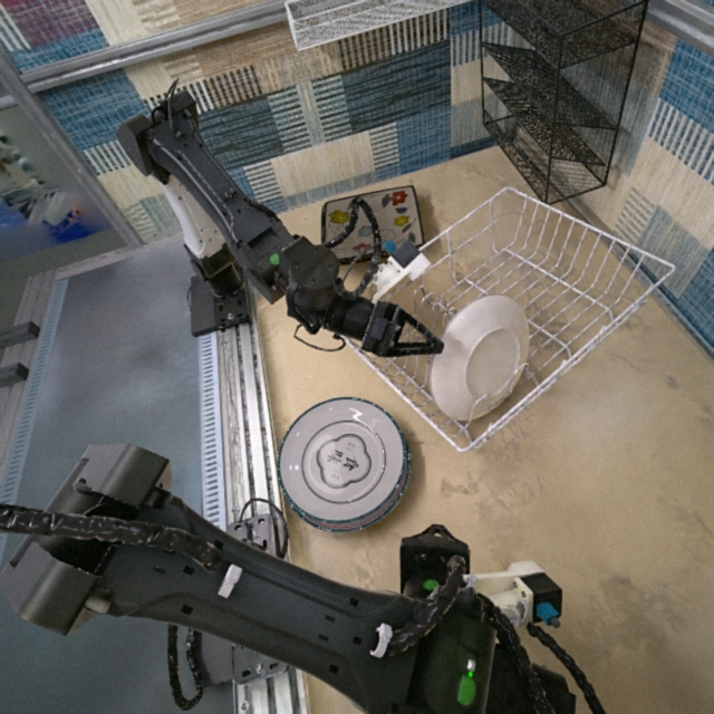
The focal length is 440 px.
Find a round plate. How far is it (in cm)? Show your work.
Location: (358, 469)
Edges: (278, 460), (405, 460)
Span in the image = 405 − 278 = 127 px
Actual span ≈ 19.8 cm
Depth = focal length × actual span / span in the image = 440 × 19.8 / 127 = 68.6 cm
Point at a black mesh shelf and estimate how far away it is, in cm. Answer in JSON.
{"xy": [538, 66], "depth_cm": 87.1}
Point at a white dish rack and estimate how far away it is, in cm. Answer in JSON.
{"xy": [349, 343], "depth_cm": 70.1}
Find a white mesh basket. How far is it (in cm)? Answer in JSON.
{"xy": [375, 21], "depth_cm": 85.0}
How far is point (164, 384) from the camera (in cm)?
88.1
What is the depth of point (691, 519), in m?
0.579
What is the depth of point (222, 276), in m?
0.901
